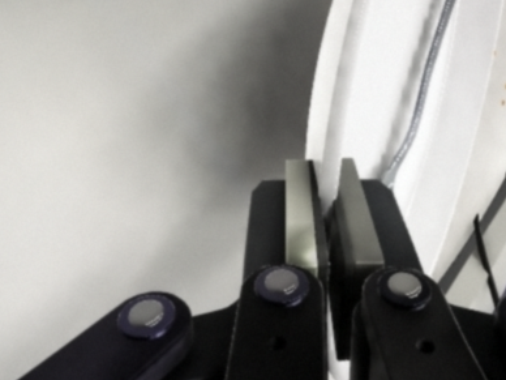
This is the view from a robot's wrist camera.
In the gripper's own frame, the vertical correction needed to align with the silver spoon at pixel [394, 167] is 0.025 meters down.
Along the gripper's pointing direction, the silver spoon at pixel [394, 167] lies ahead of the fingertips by 0.057 meters.
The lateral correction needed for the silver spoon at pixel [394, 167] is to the right.
